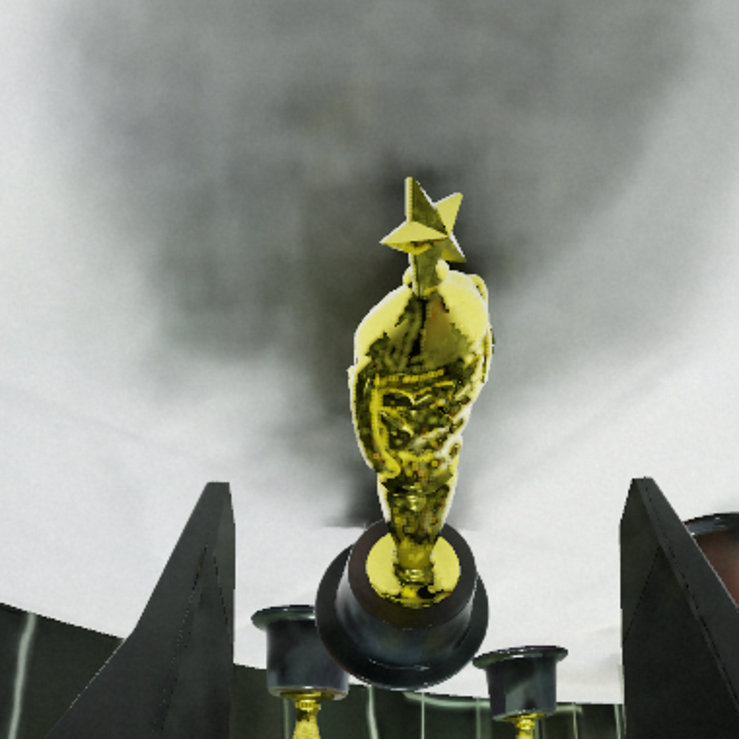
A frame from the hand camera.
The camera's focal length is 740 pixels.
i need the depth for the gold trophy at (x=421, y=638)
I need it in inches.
Approximately 7.0 inches.
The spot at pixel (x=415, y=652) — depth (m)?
Its depth is about 0.185 metres.
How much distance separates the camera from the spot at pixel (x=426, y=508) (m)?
I'd say 0.147 metres.
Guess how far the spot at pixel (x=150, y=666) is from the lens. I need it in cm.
The camera is 7.8 centimetres from the spot at pixel (x=150, y=666).
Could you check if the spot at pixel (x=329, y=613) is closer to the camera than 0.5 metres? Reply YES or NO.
YES.
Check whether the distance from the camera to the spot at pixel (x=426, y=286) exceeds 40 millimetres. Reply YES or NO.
YES.
